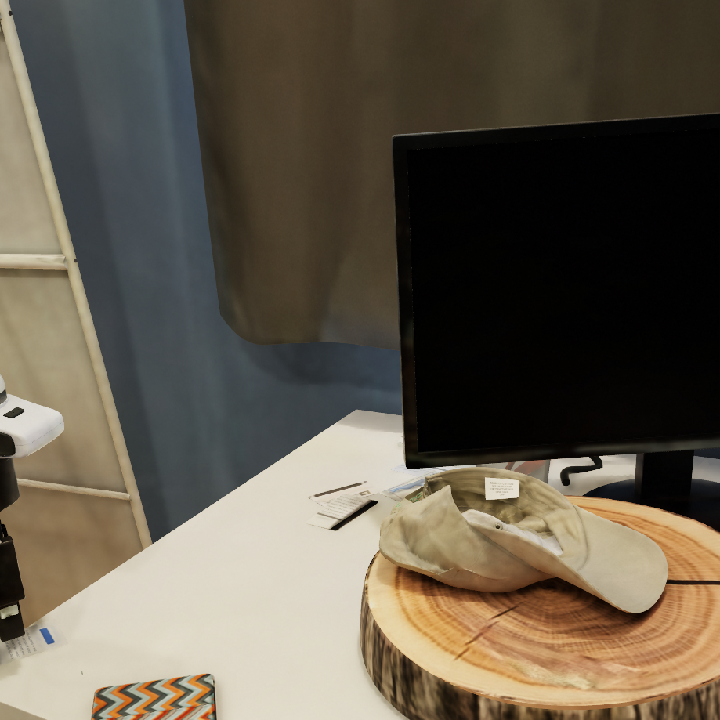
Work out how far the patterned small case seen at (193, 719) is from the camera's viewpoint. [cm] Leave out the unit.
Answer:
81.9
I want to know how far the white card seen at (349, 505) is from the camera. [cm] Leave out the unit.
Answer:
120.9
the camera and the spot at (342, 264) more than 60 cm apart? Yes or no?
Answer:
Yes
How far does the beige cap seen at (461, 536) lie from the point of view of this shot, in cm? Leave out the unit.
Answer:
85.1
Okay, the spot at (372, 327) versus the spot at (503, 315): which one's closer to the camera?
Answer:
spot at (503, 315)
the depth at the spot at (179, 74), in cm? Leave out the unit.
Answer:
152.2
Distance of the spot at (640, 409) from camera < 140 cm? Yes or no?
Answer:
Yes
whats closer to the camera the spot at (627, 160) or the spot at (52, 472)
Answer:
spot at (627, 160)
